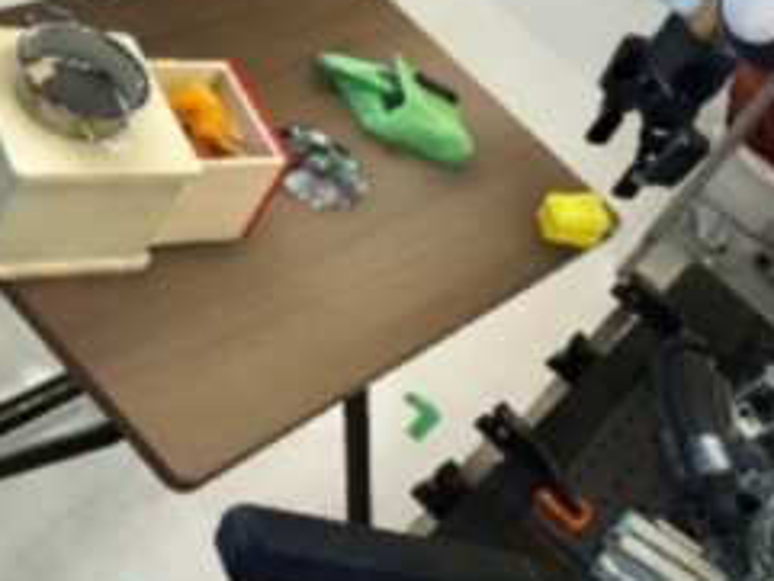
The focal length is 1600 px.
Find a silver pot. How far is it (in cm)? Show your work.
Pixel: (114, 75)
Opposite edges: (16, 53), (140, 108)
Apparent size = √((140 − 16)² + (108 − 53)²) = 136 px
True size ≈ 9.4 cm
Distance = focal length × true size ÷ apparent size = 1600 × 9.4 ÷ 136 = 110.6 cm
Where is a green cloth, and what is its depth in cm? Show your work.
Pixel: (425, 126)
Opposite edges: (326, 54), (471, 151)
Apparent size = √((471 − 326)² + (151 − 54)²) = 174 px
True size ≈ 16.3 cm
Distance = focal length × true size ÷ apparent size = 1600 × 16.3 ÷ 174 = 149.9 cm
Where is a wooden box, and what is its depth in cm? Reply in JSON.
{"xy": [4, 210], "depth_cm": 110.1}
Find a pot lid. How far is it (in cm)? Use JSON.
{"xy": [322, 171], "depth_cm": 139.8}
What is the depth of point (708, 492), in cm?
122.4
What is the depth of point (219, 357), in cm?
118.7
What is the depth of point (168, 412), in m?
1.126
